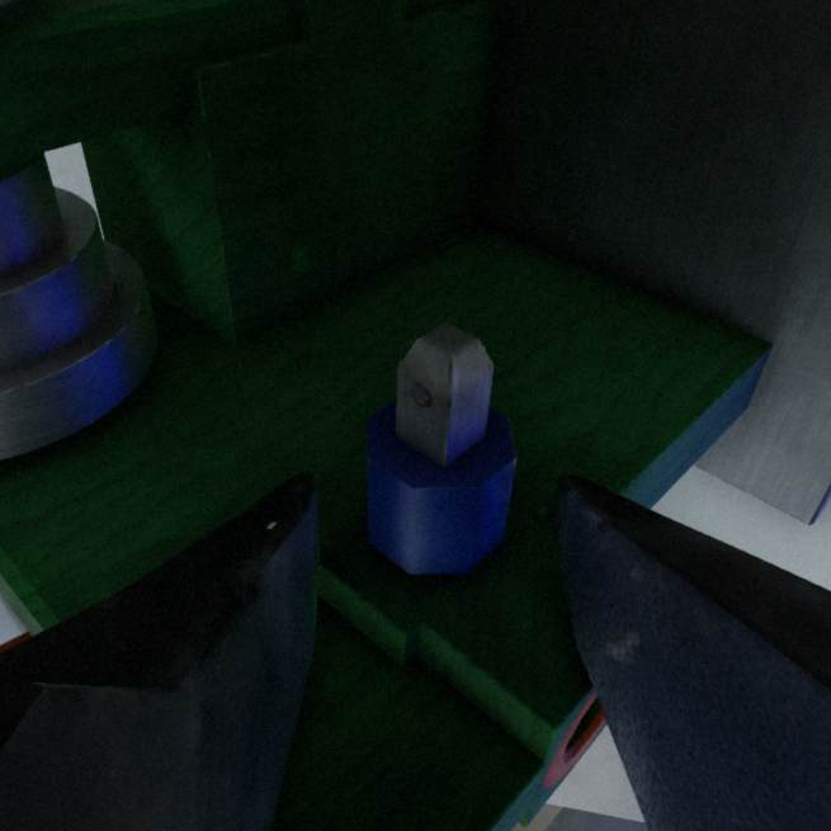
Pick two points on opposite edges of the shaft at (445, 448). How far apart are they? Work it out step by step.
True size ≈ 2.0 cm
Edges: (367, 448), (514, 448)
Size in the image = 514 - 367 = 147 px
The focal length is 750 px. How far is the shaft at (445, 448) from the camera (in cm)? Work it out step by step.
Depth = focal length * true size / size in the image = 750 * 2.0 / 147 = 10.2 cm
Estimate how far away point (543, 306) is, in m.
0.17
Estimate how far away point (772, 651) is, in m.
0.06
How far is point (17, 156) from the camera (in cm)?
11.2
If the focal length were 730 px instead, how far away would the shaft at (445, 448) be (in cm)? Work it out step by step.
Depth = focal length * true size / size in the image = 730 * 2.0 / 147 = 9.9 cm
